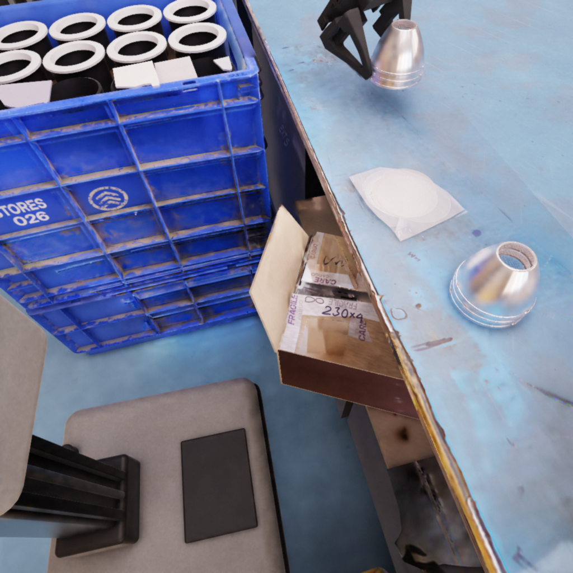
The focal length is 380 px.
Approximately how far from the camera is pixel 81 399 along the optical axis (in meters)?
1.147

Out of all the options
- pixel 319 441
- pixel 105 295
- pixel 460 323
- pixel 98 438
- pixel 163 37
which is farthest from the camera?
pixel 319 441

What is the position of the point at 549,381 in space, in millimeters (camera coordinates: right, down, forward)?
(221, 80, 321)

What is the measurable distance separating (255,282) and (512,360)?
284mm

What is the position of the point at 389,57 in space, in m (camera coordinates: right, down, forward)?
(0.130, -0.287, 0.481)

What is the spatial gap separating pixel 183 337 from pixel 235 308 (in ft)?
0.661

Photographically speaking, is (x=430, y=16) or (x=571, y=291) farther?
(x=430, y=16)

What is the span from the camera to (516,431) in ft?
0.984

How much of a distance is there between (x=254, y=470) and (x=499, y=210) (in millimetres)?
714

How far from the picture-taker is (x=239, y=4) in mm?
1112

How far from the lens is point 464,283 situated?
344mm

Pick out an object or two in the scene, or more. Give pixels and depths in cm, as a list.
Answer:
- stacked reflector [485, 278]: 32.5 cm
- white disc [418, 200]: 42.8 cm

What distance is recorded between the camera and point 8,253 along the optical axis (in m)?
0.814

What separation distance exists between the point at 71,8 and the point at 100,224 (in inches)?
18.82

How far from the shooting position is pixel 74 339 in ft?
3.713

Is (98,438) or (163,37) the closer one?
(163,37)

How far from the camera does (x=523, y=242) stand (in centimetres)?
40.4

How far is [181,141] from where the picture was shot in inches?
28.30
